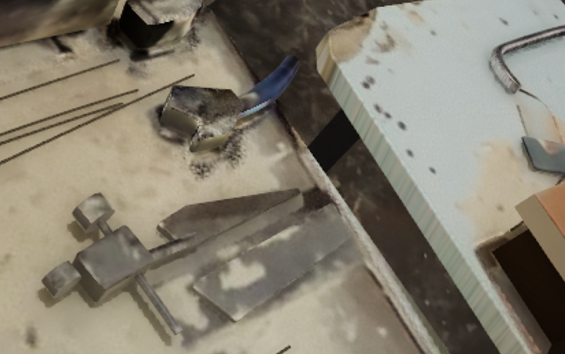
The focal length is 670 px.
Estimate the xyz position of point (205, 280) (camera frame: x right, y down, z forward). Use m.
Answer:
(-0.036, 0.048, 0.309)

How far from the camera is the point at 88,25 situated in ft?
1.167

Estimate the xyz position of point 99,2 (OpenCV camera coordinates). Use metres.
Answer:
(-0.094, -0.090, 0.344)

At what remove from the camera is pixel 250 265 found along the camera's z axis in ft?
1.064

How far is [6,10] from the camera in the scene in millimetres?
307

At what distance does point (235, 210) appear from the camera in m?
0.336

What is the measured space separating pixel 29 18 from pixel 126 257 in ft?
0.426

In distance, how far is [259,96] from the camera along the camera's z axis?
0.373 metres

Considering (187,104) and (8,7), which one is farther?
(187,104)

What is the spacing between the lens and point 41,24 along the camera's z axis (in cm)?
33.1

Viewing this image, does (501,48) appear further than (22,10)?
Yes

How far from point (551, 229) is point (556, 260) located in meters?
0.014

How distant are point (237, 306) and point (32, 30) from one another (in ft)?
0.557

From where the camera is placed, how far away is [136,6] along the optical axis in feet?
1.155

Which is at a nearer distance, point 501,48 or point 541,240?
point 541,240

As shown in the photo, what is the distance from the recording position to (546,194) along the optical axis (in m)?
0.306

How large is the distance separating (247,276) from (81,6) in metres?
0.160
